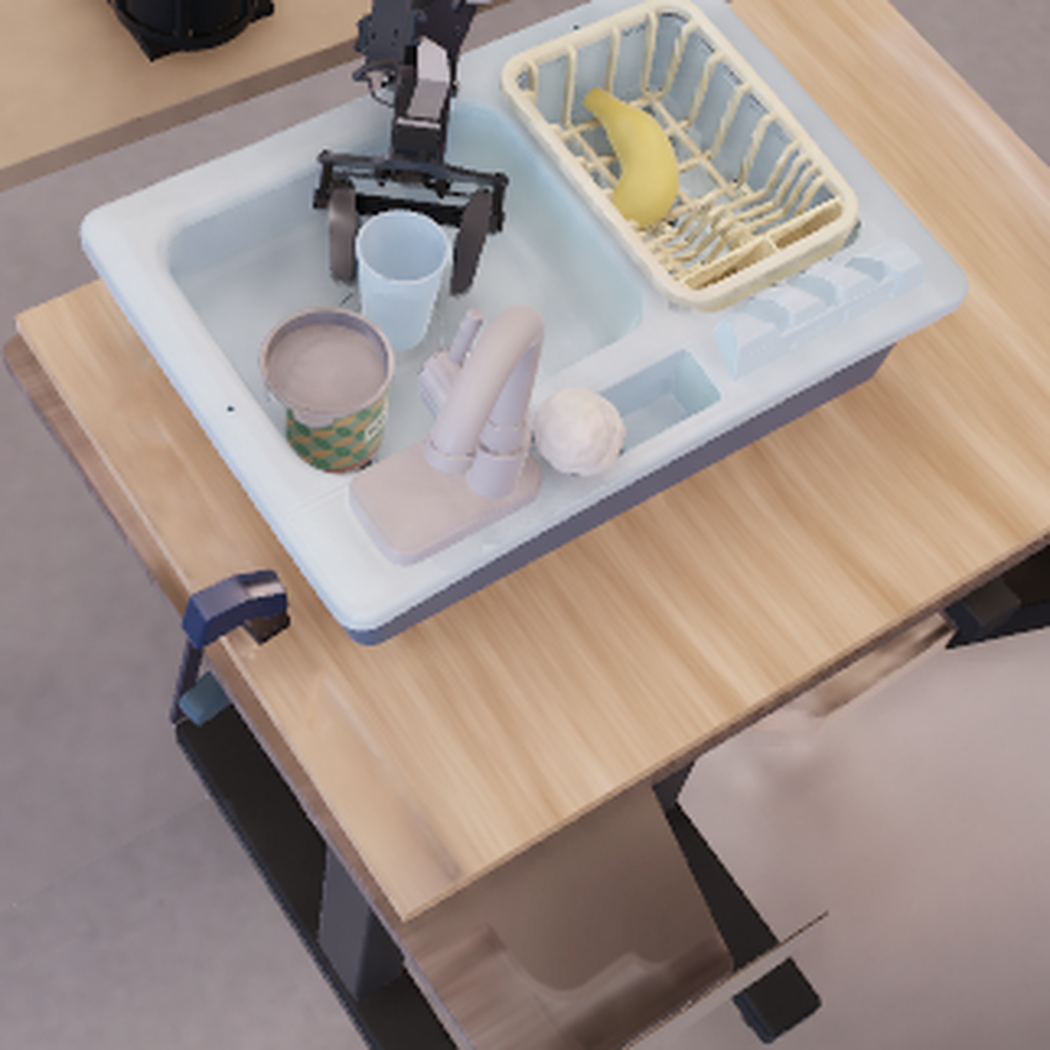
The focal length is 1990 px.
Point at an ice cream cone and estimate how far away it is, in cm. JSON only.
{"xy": [572, 448], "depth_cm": 92.9}
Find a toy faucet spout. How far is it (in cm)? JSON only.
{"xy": [513, 340], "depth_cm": 80.8}
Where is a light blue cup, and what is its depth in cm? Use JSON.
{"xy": [415, 262], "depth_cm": 104.7}
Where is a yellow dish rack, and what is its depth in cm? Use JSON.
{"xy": [826, 236], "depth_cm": 105.4}
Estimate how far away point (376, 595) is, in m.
0.923
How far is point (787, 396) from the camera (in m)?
1.022
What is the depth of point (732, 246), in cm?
108.2
